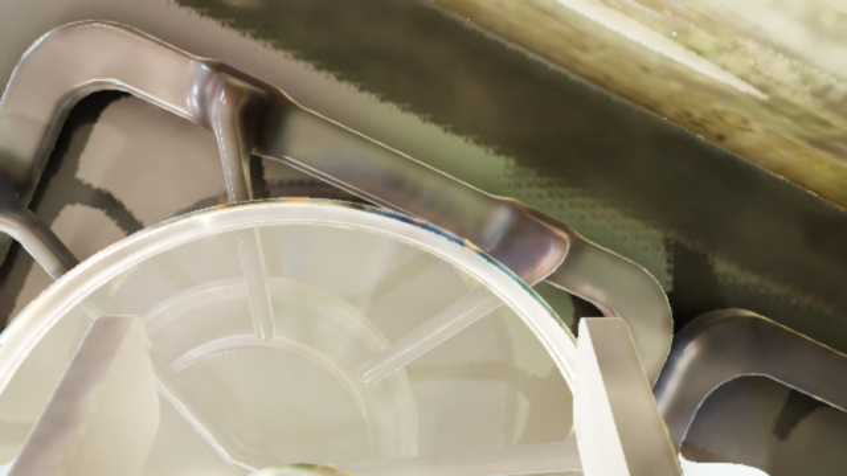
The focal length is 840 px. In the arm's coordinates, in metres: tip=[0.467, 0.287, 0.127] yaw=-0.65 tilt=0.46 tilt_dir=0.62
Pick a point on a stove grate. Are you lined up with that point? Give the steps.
Stove grate: pixel (45, 79)
Where the gripper would land: (339, 268)
Error right in the image ≈ -0.083 m
Error up in the image ≈ 0.051 m
Image right, in the arm's axes = (cos(yaw), sin(yaw)) = (cos(-0.65), sin(-0.65)) = (0.796, -0.605)
Image up, in the arm's axes = (-sin(yaw), cos(yaw)) = (0.605, 0.796)
Move = error right · image right + error up · image up = -0.083 · (0.796, -0.605) + 0.051 · (0.605, 0.796) = (-0.035, 0.091) m
Goal = tip + move = (0.467, 0.287) + (-0.035, 0.091) = (0.432, 0.378) m
Distance to move = √((-0.035)² + 0.091²) = 0.097 m
Lined up (within 0.02 m)? 0.097 ≥ 0.02, so no
